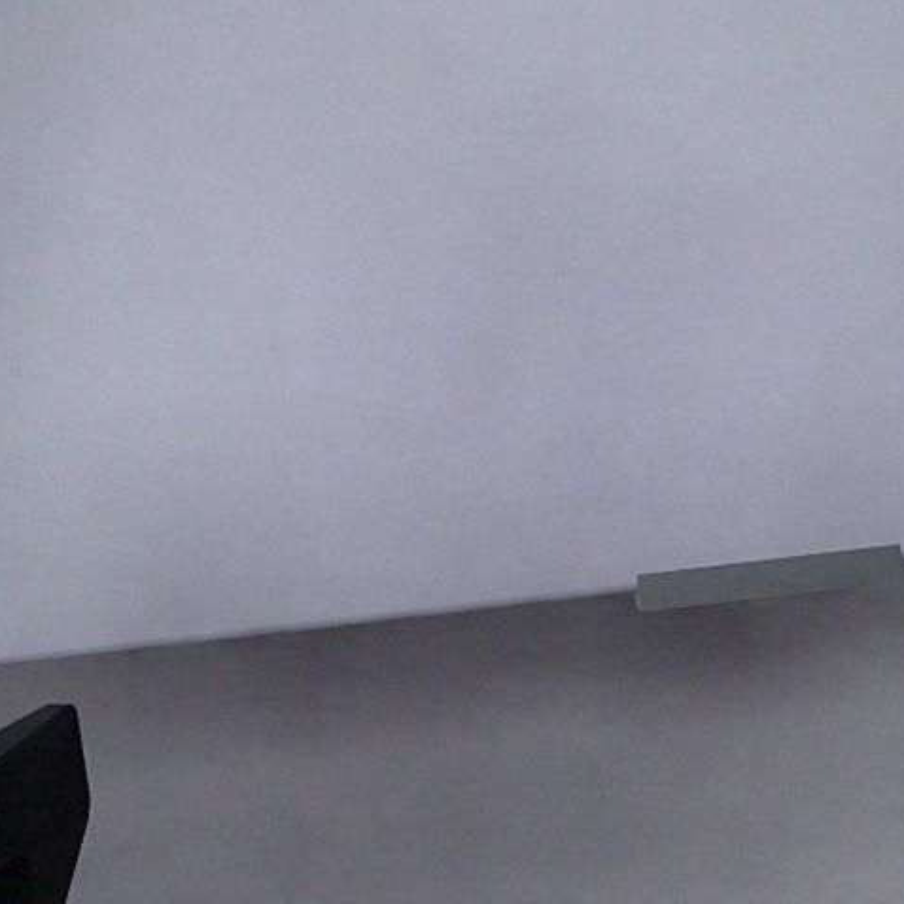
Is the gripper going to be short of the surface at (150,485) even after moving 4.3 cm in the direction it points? Yes.
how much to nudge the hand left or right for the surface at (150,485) Left: 5.9 cm.
